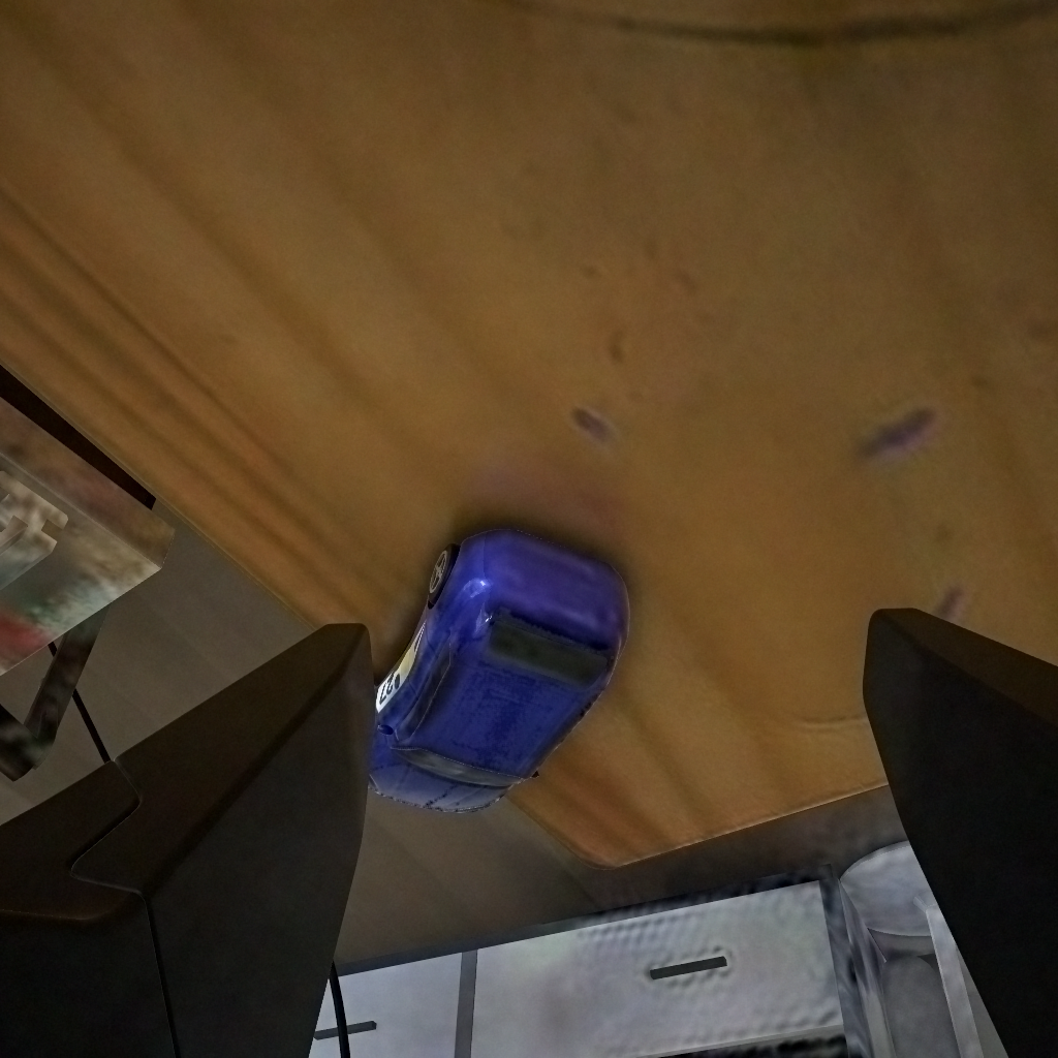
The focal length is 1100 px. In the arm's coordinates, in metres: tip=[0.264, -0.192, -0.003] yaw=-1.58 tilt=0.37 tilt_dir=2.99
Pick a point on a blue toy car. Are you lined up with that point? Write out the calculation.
Blue toy car: at (453, 730)
Where the gripper would land: (607, 326)
Gap right in the picture ≈ -0.024 m
Gap up in the picture ≈ -0.062 m
Picture right, in the arm's axes = (cos(yaw), sin(yaw)) = (cos(-1.58), sin(-1.58)) = (-0.009, -1.000)
Picture up, in the arm's axes = (-sin(yaw), cos(yaw)) = (1.000, -0.009)
Move = gap right × picture right + gap up × picture up = -0.024 × (-0.009, -1.000) + (-0.062) × (1.000, -0.009) = (-0.062, 0.025) m
New position = tip + move = (0.264, -0.192) + (-0.062, 0.025) = (0.202, -0.167) m
Length of the move = √((-0.062)² + 0.025²) = 0.067 m
Lined up (within 0.02 m)? 0.067 ≥ 0.02, so no
